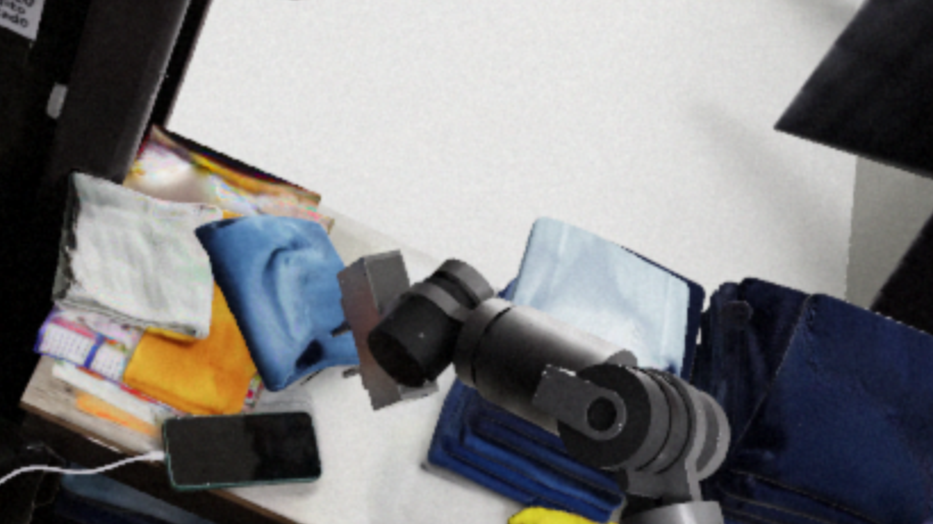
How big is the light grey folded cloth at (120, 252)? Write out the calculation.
Physical span: about 16.4 cm
Edges: (61, 241), (211, 270)
Span in pixels = sqrt((211 - 61)^2 + (270 - 241)^2) = 153 px
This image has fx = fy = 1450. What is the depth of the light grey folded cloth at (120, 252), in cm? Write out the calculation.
Depth = focal length * physical span / span in pixels = 1450 * 16.4 / 153 = 155.4 cm
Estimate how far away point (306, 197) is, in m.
1.726
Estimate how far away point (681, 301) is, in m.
1.585
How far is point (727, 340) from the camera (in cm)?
151.2
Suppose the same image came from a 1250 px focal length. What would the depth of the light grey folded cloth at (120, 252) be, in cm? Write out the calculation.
Depth = focal length * physical span / span in pixels = 1250 * 16.4 / 153 = 134.0 cm
